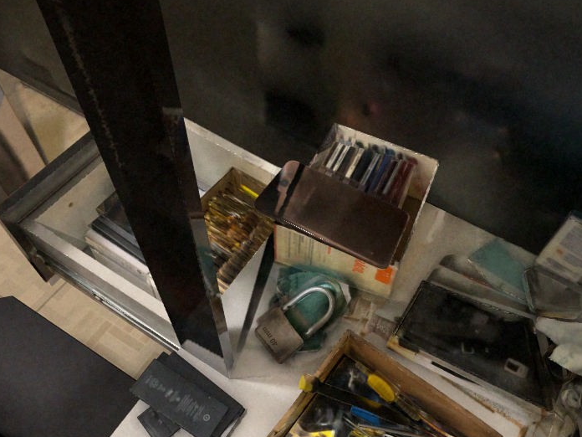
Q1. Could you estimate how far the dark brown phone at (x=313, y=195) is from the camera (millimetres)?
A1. Roughly 565 mm

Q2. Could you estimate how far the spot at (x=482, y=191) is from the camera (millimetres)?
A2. Roughly 1138 mm

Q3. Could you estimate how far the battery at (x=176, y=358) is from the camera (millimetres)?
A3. Roughly 543 mm

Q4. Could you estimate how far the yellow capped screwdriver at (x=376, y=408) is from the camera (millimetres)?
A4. Roughly 481 mm

